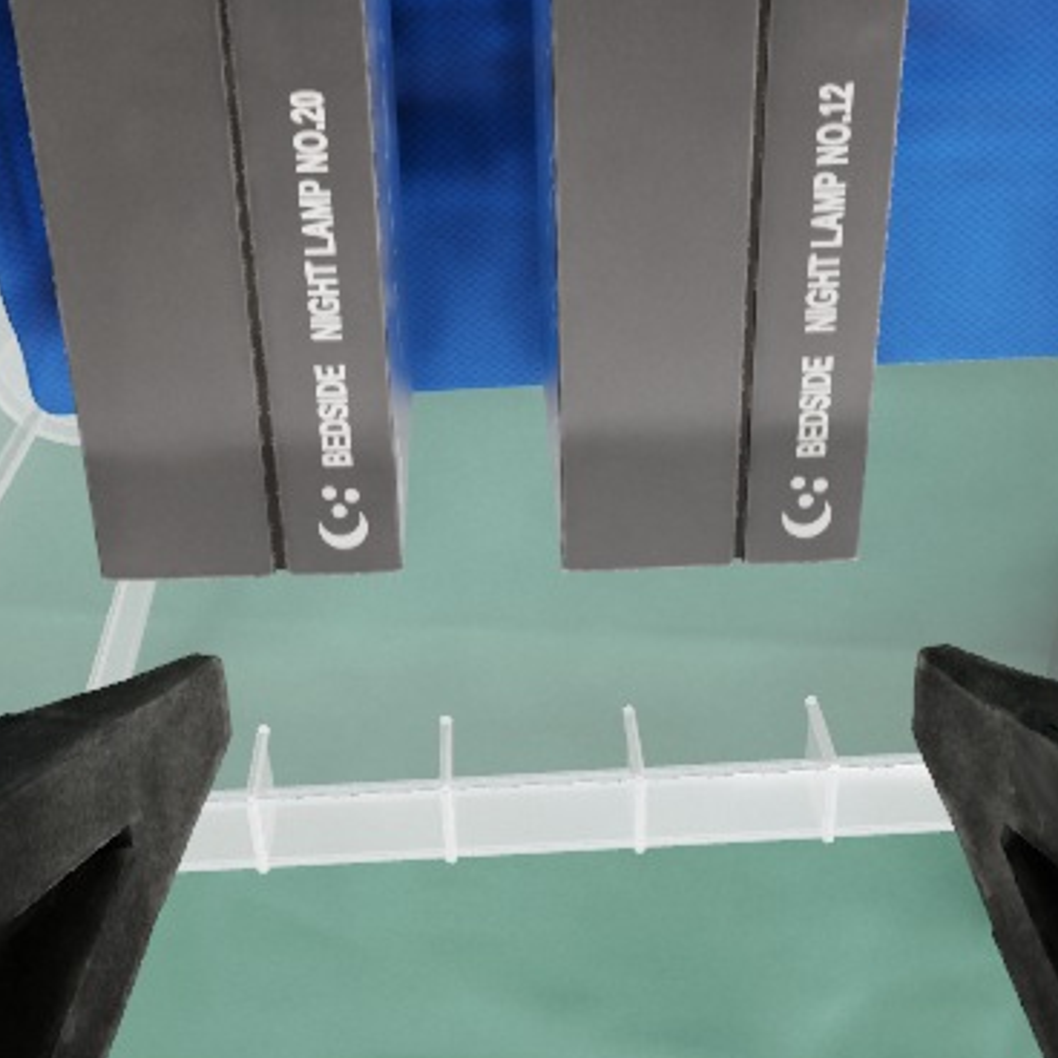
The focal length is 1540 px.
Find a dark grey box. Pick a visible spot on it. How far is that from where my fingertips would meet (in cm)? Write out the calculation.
Where the fingertips would meet: at (564, 664), depth ~ 16.1 cm
Dark grey box: at (104, 139), depth ~ 23.2 cm
Ahead = object depth - fingertip depth = 23.2 - 16.1 = 7.1 cm
Right of the fingertips ~ -6.6 cm
Down from the fingertips ~ -7.6 cm
Straight-line distance = sqrt(ahead**2 + right**2 + down**2) = sqrt(7.1**2 + (-6.6)**2 + (-7.6)**2) = 12.3 cm
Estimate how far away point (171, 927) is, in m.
0.47
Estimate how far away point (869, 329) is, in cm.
24.8
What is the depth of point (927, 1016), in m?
0.50
